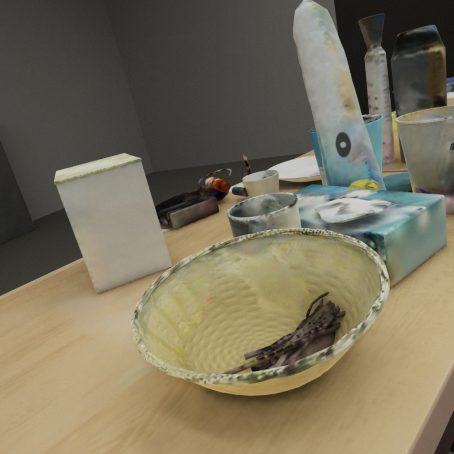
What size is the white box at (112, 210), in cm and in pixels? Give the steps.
True span ≈ 18.4 cm
Endpoints: (94, 160), (137, 279)
Span in the image = √((137 − 94)² + (279 − 160)²) = 127 px
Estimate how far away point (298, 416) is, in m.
0.264
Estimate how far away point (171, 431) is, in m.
0.276
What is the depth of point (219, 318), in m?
0.373
